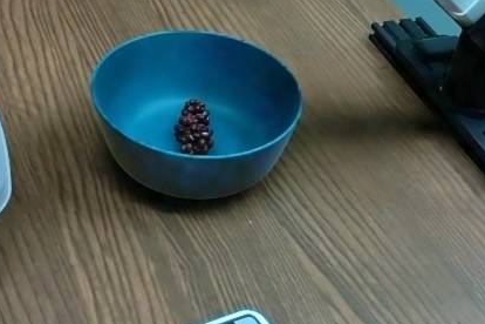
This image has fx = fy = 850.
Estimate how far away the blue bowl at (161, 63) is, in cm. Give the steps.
Actual span: about 16.2 cm
Edges: (97, 115), (299, 115)
Span in the image = 299 - 97 = 202 px
Depth = focal length * actual span / span in the image = 850 * 16.2 / 202 = 68.2 cm
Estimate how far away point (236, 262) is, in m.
0.644
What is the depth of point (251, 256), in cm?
65.1
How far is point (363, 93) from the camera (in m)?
0.831
